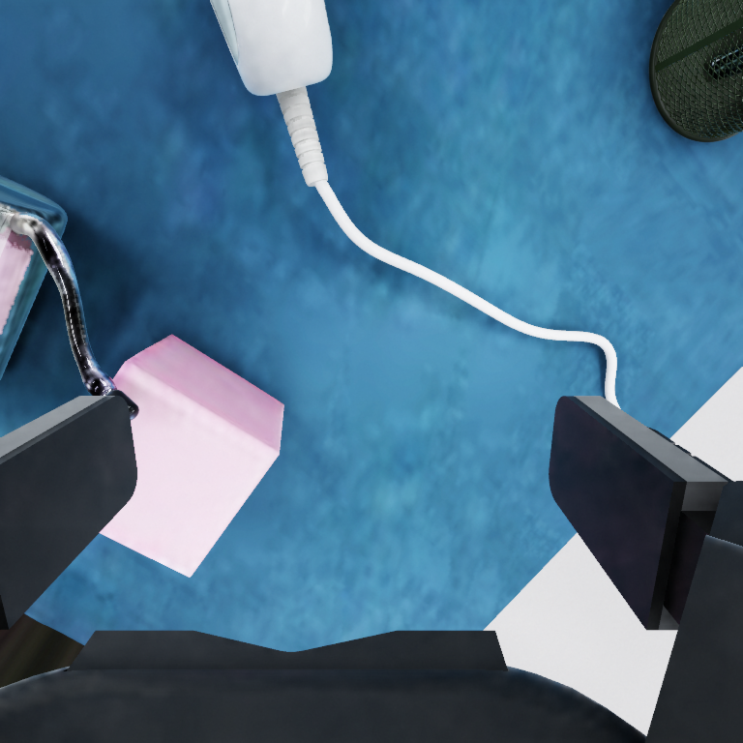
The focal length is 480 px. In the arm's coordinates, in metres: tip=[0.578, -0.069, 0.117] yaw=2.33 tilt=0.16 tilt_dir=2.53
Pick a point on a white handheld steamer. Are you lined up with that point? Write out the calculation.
White handheld steamer: at (260, 44)
Going straight down, the gripper lands at: (315, 326)
Offset right in the image ≈ -0.018 m
Offset up in the image ≈ 0.103 m
Image right, in the arm's axes = (cos(yaw), sin(yaw)) = (cos(2.33), sin(2.33)) = (-0.688, 0.725)
Image up, in the arm's axes = (-sin(yaw), cos(yaw)) = (-0.725, -0.688)
Move = offset right × image right + offset up × image up = -0.018 × (-0.688, 0.725) + 0.103 × (-0.725, -0.688) = (-0.062, -0.084) m
Goal = tip + move = (0.578, -0.069) + (-0.062, -0.084) = (0.516, -0.153) m
Distance to move = √((-0.062)² + (-0.084)²) = 0.104 m
Lined up (within 0.02 m)? 0.104 ≥ 0.02, so no
